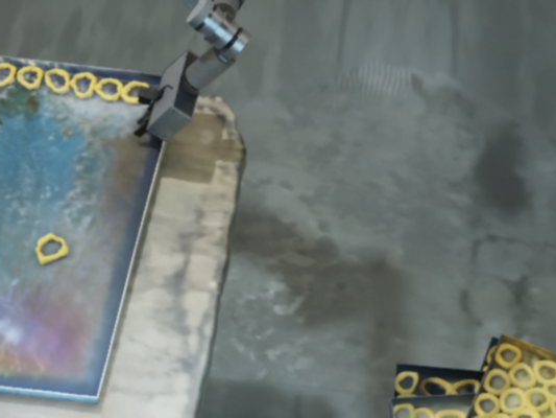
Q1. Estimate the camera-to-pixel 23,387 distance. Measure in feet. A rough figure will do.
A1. 9 feet

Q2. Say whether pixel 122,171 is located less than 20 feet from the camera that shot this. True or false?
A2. true

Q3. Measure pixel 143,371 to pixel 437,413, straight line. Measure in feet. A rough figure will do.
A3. 2 feet

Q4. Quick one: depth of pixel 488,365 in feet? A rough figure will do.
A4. 9 feet

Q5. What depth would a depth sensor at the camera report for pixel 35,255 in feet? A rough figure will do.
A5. 9 feet

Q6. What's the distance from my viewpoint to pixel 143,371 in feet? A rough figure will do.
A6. 9 feet

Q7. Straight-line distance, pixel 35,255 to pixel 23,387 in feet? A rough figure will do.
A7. 1 foot

